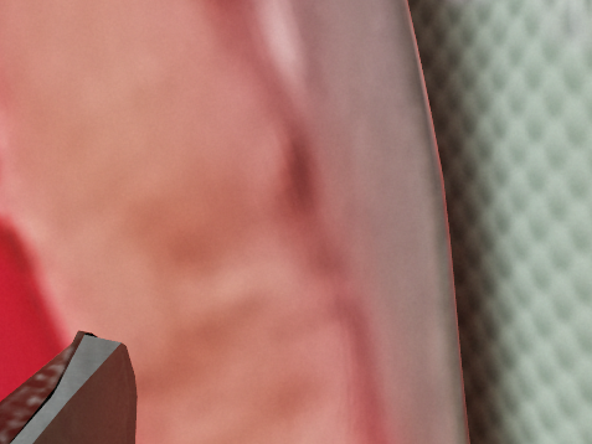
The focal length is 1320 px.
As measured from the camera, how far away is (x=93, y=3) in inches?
7.18

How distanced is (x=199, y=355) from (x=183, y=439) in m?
0.014

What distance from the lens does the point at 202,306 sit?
0.186 meters

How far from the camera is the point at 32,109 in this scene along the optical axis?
0.189m

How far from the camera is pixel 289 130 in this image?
0.179 metres

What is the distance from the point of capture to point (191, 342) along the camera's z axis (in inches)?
7.40

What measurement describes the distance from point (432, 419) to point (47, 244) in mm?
61

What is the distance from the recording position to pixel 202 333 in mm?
187

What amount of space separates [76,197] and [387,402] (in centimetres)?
5.2

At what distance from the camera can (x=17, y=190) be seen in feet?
0.632

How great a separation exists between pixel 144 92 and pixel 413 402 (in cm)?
5.5

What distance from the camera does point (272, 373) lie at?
18.6 cm

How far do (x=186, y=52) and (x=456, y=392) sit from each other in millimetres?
58

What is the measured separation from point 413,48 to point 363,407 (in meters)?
0.050

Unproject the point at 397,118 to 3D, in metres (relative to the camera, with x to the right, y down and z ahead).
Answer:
(0.013, -0.013, 0.174)

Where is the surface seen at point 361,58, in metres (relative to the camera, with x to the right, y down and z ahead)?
(0.009, -0.021, 0.174)

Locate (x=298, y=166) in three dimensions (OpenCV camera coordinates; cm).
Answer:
(0.0, -0.7, 17.9)

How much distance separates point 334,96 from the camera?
0.578ft
